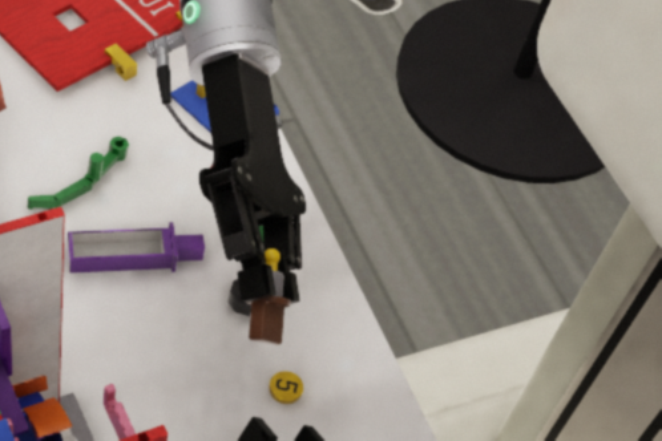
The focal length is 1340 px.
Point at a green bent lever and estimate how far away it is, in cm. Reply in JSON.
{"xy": [103, 165], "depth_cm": 103.7}
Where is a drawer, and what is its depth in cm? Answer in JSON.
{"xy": [144, 253], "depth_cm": 99.9}
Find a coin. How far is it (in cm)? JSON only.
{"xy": [290, 393], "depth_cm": 93.8}
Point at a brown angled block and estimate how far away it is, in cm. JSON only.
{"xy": [263, 319], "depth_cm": 77.2}
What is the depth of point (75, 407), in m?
0.903
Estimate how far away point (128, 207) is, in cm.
102.8
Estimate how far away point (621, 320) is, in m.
1.112
